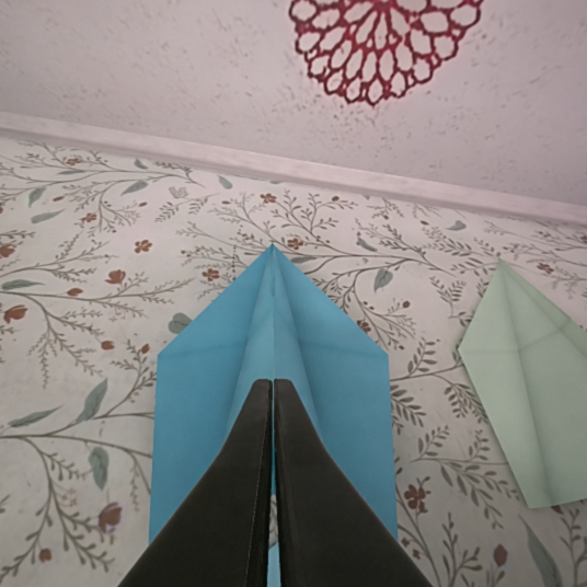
Q1. Determine whether the point at 326,158 is positioned at a distance of less than 17 cm from the camera. Write 1 for yes and 0 for no.
A1. 0

Q2. Tell me the distance between the point at 446,287 and the mint paper plane at 515,332. Reply in plain English.
A2. Close to 6.3 cm.

Q3. The point at 560,182 is it farther from camera than the point at 446,287? Write 1 for yes and 0 for no.
A3. 1

Q4. Need the camera-distance difference: the point at 405,167 minus the point at 110,196. Reply in plain English.
A4. 8.6 cm more distance.

Q5. Please compute the straight-line distance between the point at 405,167 and the point at 115,207. Reply in plain English.
A5. That's roughly 35.1 cm.

